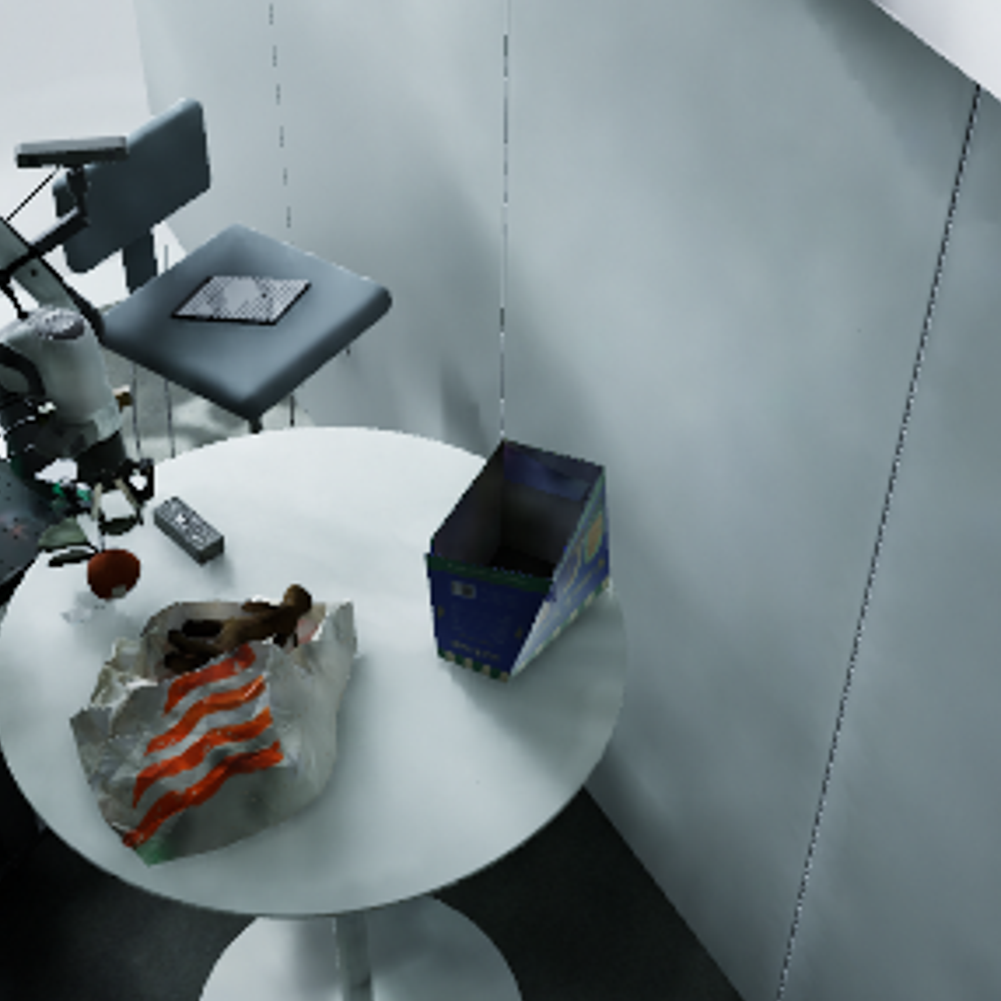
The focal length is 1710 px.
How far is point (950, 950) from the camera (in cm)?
246.6
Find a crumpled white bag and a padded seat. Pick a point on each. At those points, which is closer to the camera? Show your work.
Crumpled white bag: pixel (225, 754), depth ≈ 221.5 cm
Padded seat: pixel (243, 355), depth ≈ 329.5 cm
Comparison: 221.5 < 329.5
Answer: crumpled white bag
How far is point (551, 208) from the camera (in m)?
2.825
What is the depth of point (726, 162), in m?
2.315
